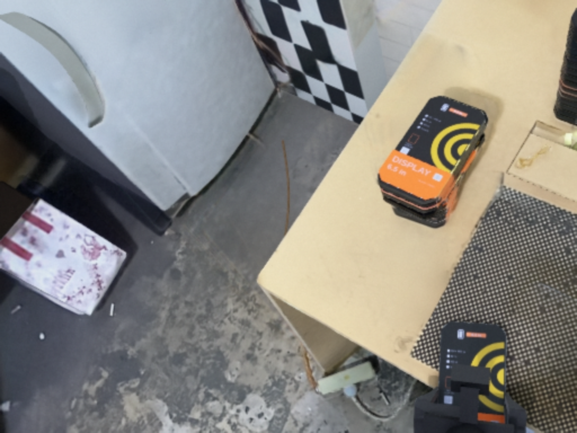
Question: The beige board seen at (552, 176) nearer to the lens than the spot at (24, 3)? Write 1 for yes and 0 for no.
Answer: 1

Question: How far off is the spot at (145, 197) from whoever took this picture (m)? Leave out the unit.
Answer: 1.95

Question: Range to the spot at (20, 334) (m)? Leave out the unit.
Answer: 1.98

Question: Work out how far the spot at (80, 388) is from the camera's viewpoint. Measure in m. Leave out the unit.
Answer: 1.86

Question: How far are the beige board seen at (552, 176) and the spot at (232, 314) from each other (m)? Leave out the unit.
Answer: 1.05

Question: Guess how far the spot at (232, 314) is from the lens. Measure in m. Leave out the unit.
Answer: 1.85

